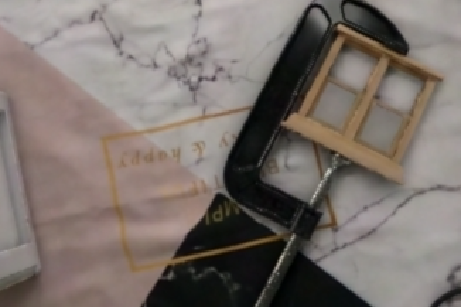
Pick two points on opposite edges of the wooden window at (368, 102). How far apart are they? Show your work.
Physical size ≈ 14.5 cm
Endpoints: (342, 156), (394, 51)
Size in the image = √((394 − 342)² + (156 − 51)²) = 117 px
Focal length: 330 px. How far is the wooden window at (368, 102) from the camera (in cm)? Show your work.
Distance = focal length × physical size ÷ size in the image = 330 × 14.5 ÷ 117 = 40.9 cm
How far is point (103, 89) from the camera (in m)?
0.425
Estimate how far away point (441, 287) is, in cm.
40.4
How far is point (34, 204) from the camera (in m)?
0.416
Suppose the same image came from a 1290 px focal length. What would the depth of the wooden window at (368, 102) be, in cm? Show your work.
Distance = focal length × physical size ÷ size in the image = 1290 × 14.5 ÷ 117 = 159.9 cm
